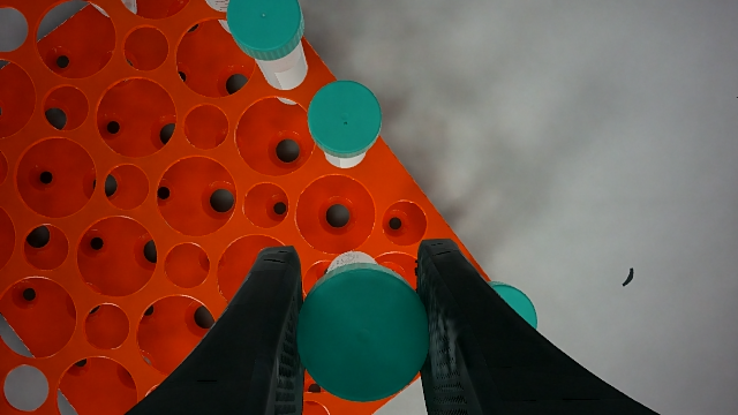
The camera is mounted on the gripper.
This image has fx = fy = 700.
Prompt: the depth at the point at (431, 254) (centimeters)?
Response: Approx. 11.0cm.

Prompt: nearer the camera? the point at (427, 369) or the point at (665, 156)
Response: The point at (427, 369).

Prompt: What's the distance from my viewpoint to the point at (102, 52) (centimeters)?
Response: Approx. 30.3cm.

